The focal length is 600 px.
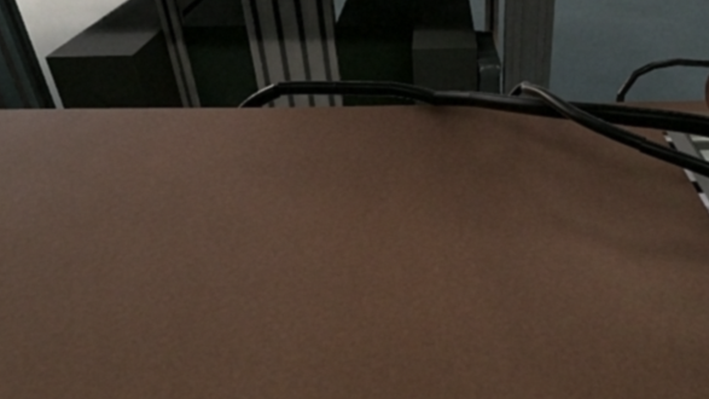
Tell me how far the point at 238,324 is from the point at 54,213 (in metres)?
0.127

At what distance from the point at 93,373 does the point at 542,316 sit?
15.8 cm

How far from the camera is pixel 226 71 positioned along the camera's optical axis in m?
1.230

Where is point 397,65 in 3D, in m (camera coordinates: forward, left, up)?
(1.159, -0.091, 0.264)

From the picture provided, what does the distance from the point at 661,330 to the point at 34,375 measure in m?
0.220

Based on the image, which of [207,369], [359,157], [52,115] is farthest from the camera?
[52,115]

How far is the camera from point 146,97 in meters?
1.135

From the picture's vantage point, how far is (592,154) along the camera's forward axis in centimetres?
30.9

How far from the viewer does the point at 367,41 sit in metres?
1.137

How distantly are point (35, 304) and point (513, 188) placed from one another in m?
0.205

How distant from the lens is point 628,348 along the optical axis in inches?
8.23

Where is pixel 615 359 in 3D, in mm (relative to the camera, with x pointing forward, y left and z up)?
(207, -93, -56)

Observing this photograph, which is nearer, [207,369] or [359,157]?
[207,369]

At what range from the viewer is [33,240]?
1.007 ft

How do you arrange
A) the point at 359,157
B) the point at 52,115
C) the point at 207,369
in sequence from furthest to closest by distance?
1. the point at 52,115
2. the point at 359,157
3. the point at 207,369

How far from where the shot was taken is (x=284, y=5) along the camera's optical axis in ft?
3.661

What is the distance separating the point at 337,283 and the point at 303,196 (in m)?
0.065

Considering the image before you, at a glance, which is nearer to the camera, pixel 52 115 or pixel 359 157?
pixel 359 157

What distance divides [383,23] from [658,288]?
0.970 metres

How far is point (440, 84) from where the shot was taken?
3.416 ft

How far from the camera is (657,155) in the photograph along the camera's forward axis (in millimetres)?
205

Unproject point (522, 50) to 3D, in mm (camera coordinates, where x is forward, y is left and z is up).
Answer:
(952, -284, 252)

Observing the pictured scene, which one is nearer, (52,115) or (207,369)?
(207,369)
